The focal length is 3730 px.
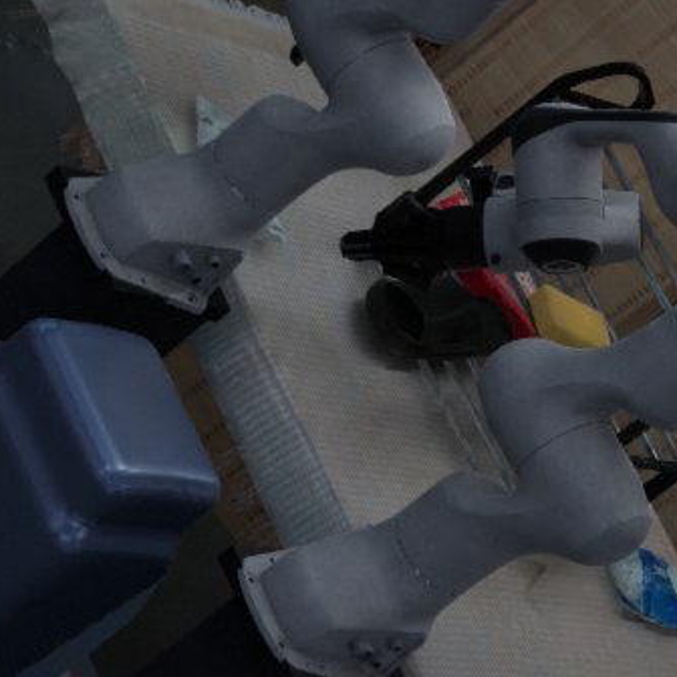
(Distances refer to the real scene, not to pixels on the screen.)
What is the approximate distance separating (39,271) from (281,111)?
1.180 ft

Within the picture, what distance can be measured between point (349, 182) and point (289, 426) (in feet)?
1.756

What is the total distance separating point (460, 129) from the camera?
502.3 cm

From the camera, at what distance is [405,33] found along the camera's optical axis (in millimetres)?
4048

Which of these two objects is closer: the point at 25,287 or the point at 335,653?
the point at 335,653

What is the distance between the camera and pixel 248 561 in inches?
154.77

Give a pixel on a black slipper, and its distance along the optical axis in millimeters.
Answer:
(418, 321), 4514 millimeters

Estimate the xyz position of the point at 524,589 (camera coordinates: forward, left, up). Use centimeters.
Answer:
(439.1, -21.9, -29.5)

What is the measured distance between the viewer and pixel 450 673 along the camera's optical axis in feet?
13.611

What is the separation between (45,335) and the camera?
12.827 ft

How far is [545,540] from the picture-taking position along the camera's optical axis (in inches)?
150.56

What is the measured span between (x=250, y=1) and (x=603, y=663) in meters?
1.480

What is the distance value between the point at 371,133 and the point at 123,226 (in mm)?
298

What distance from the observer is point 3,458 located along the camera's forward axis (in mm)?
3906

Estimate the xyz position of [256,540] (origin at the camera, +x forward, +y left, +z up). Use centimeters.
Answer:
(531.9, 11.6, -28.9)

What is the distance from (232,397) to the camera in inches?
168.78

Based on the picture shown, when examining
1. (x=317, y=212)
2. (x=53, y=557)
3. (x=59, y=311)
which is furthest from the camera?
(x=317, y=212)

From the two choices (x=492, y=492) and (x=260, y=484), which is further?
(x=260, y=484)
